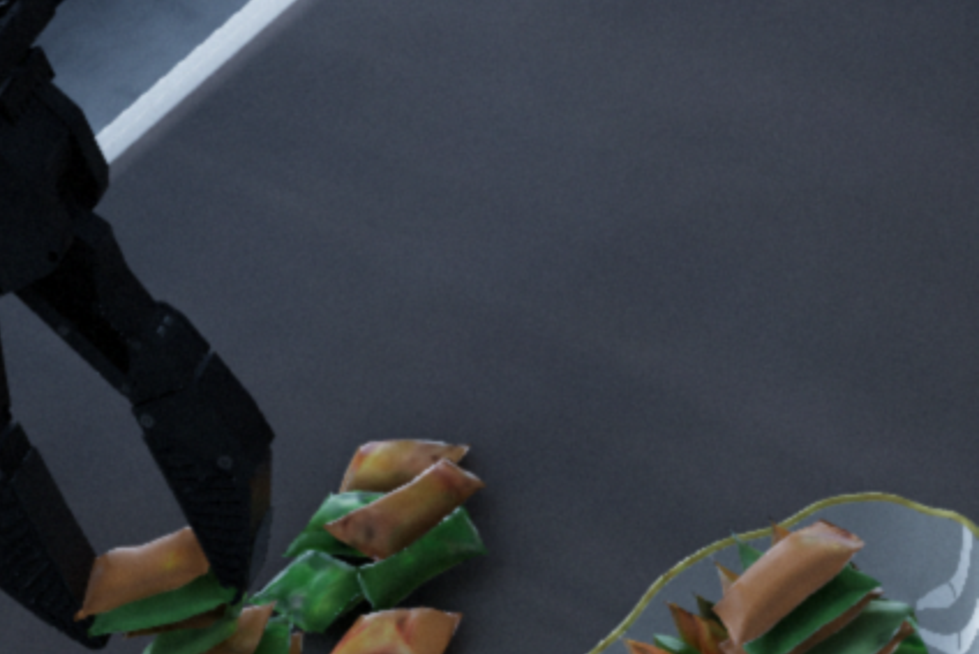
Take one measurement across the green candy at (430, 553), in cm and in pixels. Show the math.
Physical size ~ 4.3 cm
Endpoints: (365, 591), (475, 528)
Size in pixels = sqrt((475 - 365)**2 + (591 - 528)**2) = 127 px
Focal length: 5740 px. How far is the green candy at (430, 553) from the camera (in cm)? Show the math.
Depth = focal length * physical size / size in pixels = 5740 * 4.3 / 127 = 194.3 cm
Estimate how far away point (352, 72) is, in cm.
221.8
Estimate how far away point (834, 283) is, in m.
1.924
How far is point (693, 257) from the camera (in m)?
1.984
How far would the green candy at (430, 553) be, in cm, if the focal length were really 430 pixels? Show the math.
Depth = focal length * physical size / size in pixels = 430 * 4.3 / 127 = 14.6 cm
